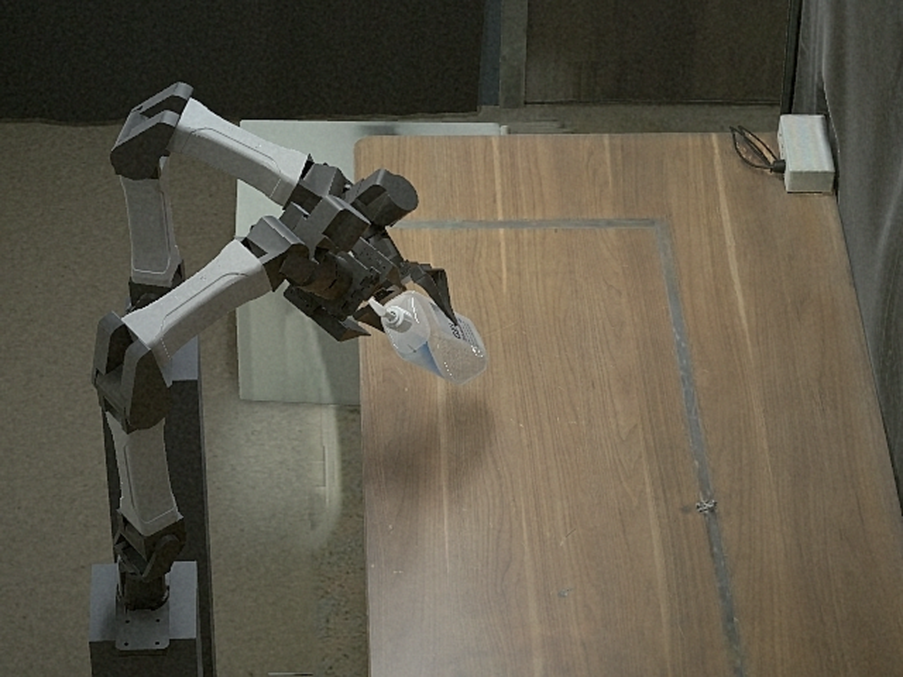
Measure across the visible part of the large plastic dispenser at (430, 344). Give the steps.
True size ≈ 8.2 cm
Edge pixels: (419, 367), (446, 316)
Size in pixels = √((446 - 419)² + (367 - 316)²) = 58 px
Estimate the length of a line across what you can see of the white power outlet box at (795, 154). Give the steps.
True size ≈ 12.9 cm
Edge pixels: (747, 163), (830, 148)
Size in pixels = √((830 - 747)² + (163 - 148)²) = 84 px
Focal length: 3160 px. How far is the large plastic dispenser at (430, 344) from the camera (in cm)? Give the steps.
Depth = focal length · true size / size in pixels = 3160 · 8.2 / 58 = 446.8 cm
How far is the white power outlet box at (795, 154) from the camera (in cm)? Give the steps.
Depth = focal length · true size / size in pixels = 3160 · 12.9 / 84 = 485.3 cm
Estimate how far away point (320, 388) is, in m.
5.721
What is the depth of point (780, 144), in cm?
490.1
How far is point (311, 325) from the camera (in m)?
5.619
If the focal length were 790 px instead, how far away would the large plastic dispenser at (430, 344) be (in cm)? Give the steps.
Depth = focal length · true size / size in pixels = 790 · 8.2 / 58 = 111.7 cm
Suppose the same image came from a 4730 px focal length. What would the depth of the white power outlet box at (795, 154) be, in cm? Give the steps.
Depth = focal length · true size / size in pixels = 4730 · 12.9 / 84 = 726.4 cm
